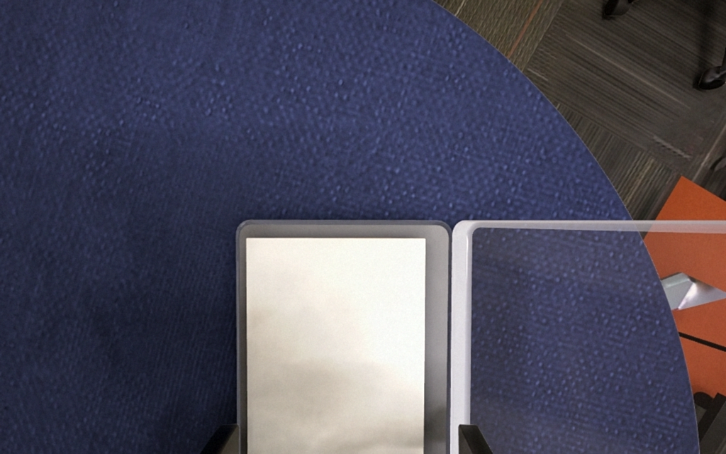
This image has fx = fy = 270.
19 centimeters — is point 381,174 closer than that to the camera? Yes
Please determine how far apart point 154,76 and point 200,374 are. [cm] 15.0 centimeters
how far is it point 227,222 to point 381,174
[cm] 8.0 centimeters
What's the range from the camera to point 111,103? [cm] 13.2 centimeters
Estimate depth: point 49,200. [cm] 13.4 centimeters
